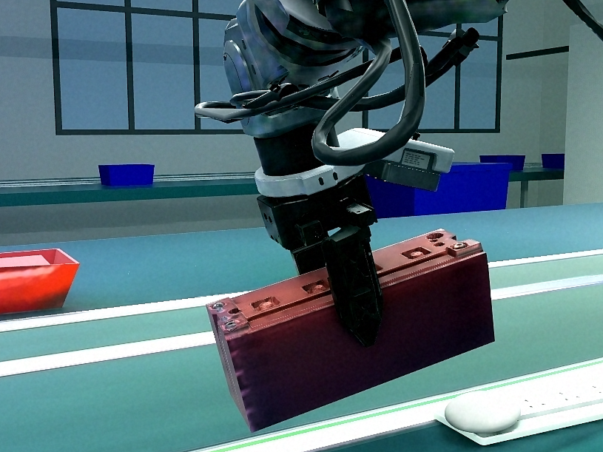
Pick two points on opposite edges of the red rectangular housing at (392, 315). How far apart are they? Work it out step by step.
Real size ≈ 18.0 cm
Edges: (223, 370), (489, 285)
Apparent size = √((489 − 223)² + (370 − 285)²) = 279 px
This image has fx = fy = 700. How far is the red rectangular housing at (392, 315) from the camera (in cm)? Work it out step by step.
Depth = focal length × real size ÷ apparent size = 700 × 18.0 ÷ 279 = 45.2 cm
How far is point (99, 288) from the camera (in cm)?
101.6
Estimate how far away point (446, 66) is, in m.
0.266
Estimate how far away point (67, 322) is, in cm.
82.8
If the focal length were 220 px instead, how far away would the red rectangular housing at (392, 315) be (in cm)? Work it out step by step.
Depth = focal length × real size ÷ apparent size = 220 × 18.0 ÷ 279 = 14.2 cm
